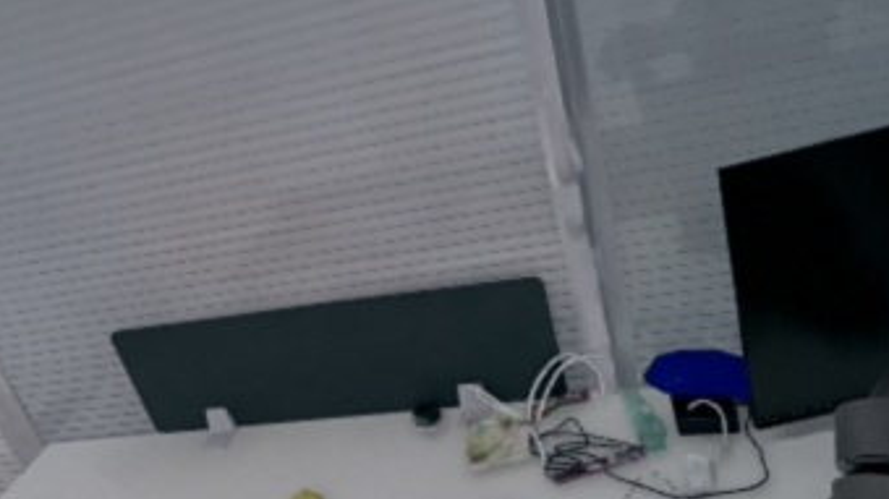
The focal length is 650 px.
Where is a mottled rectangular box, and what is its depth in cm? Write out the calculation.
Location: (492, 437)
Edge pixels: (465, 444), (530, 440)
Size in the image = sqrt((530 - 465)^2 + (444 - 440)^2) = 65 px
Real size: about 10.2 cm
Depth = focal length * real size / size in the image = 650 * 10.2 / 65 = 102.0 cm
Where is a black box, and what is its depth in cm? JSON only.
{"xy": [702, 411], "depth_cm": 97.0}
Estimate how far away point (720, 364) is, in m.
0.991
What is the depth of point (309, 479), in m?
1.090
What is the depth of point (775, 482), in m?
0.873
